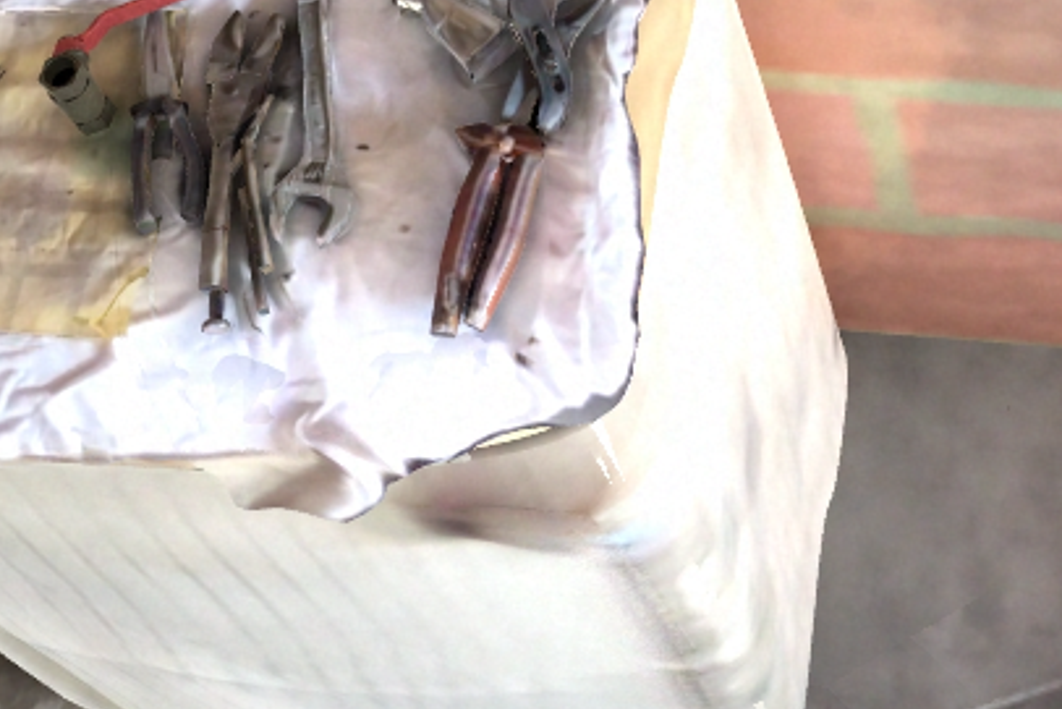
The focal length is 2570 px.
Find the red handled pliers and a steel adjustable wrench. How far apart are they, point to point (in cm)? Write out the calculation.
Red handled pliers: pixel (487, 168), depth ~ 146.3 cm
Steel adjustable wrench: pixel (317, 158), depth ~ 151.8 cm
Difference in the image plane ~ 9.7 cm
Depth difference = 151.8 - 146.3 = 5.5 cm
Straight-line distance = sqrt(difference in the image plane**2 + depth difference**2) = sqrt(9.7**2 + 5.5**2) = 11.2 cm
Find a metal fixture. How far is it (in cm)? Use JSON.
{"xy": [474, 24], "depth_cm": 151.1}
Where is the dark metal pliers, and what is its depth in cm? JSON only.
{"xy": [249, 85], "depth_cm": 155.6}
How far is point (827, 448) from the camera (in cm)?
210.4
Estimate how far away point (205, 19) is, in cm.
161.0
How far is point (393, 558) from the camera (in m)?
1.644
